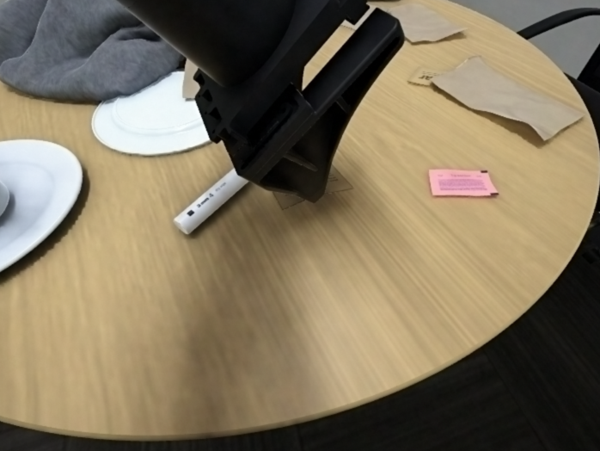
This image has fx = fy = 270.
**The brown napkin at (x=538, y=108) nearer to the lens than the point at (x=295, y=132)?
A) Yes B) No**
B

**Please report the distance between the lens and the pink sweetener packet at (x=445, y=184).
A) 126.7 centimetres B) 74.9 centimetres C) 44.3 centimetres D) 26.2 centimetres**
D

**Who's farther from the camera here, the point at (x=106, y=221) or the point at (x=152, y=383)?
A) the point at (x=152, y=383) B) the point at (x=106, y=221)**
B

**What's the 3D distance the pink sweetener packet at (x=445, y=184) to the point at (x=295, y=132)?
A) 184.5 centimetres B) 40.8 centimetres C) 86.8 centimetres D) 19.2 centimetres**
D

**What depth would a depth sensor at the camera report for the point at (x=88, y=331)?
A) 30.3 centimetres B) 19.8 centimetres C) 46.2 centimetres D) 70.4 centimetres**
B

